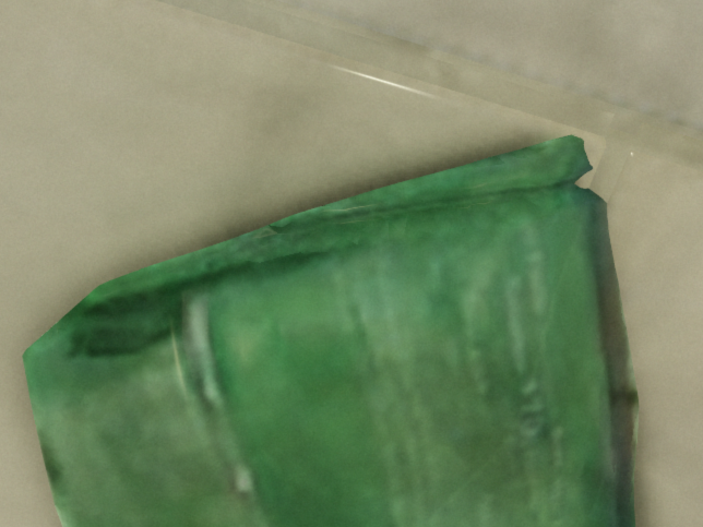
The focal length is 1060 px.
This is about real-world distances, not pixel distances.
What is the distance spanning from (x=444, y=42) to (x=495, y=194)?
2.1 centimetres

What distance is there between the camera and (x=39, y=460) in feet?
0.561

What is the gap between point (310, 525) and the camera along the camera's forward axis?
149 mm

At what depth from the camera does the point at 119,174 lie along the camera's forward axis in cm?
14.8

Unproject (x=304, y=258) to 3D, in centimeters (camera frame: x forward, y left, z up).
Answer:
(13.8, 0.6, 0.1)

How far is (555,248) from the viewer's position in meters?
0.145

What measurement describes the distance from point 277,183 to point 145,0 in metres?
0.029

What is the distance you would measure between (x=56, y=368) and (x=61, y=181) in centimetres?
2.8

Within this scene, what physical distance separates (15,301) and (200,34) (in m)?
0.049

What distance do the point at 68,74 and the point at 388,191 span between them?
4.4 centimetres

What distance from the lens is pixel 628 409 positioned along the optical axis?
16.1 cm

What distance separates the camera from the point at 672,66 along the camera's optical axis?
0.138 m

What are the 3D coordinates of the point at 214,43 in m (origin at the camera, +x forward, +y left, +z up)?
(0.140, 0.018, 0.028)

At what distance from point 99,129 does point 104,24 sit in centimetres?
1.4

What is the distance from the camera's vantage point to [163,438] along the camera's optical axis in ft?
0.455

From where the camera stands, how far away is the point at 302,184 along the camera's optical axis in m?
0.148

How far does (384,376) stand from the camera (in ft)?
0.468

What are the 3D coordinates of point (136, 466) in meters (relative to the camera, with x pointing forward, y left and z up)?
(0.141, 0.028, -0.027)
